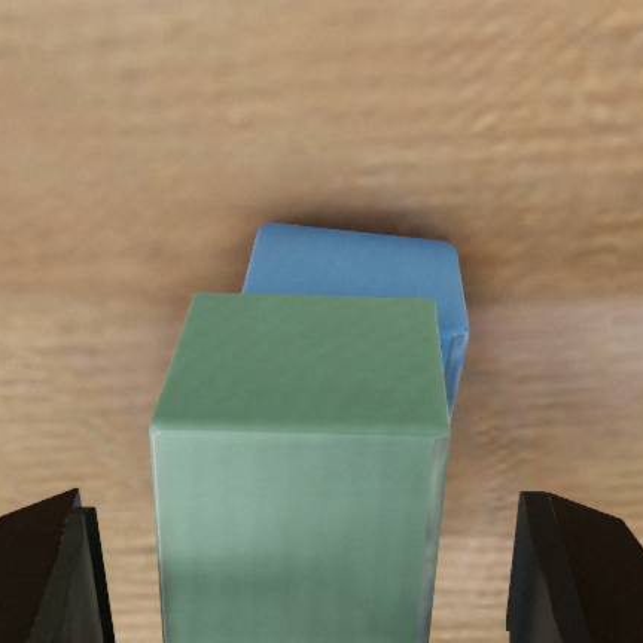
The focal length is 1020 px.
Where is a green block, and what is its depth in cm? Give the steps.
Pixel: (283, 433)
Opposite edges: (151, 467), (446, 467)
Apparent size = 446 − 151 = 295 px
Actual size ≈ 3.0 cm
Depth = focal length × actual size ÷ apparent size = 1020 × 3.0 ÷ 295 = 10.4 cm
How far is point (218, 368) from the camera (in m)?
0.110
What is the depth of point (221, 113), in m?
0.146
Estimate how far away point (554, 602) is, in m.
0.104
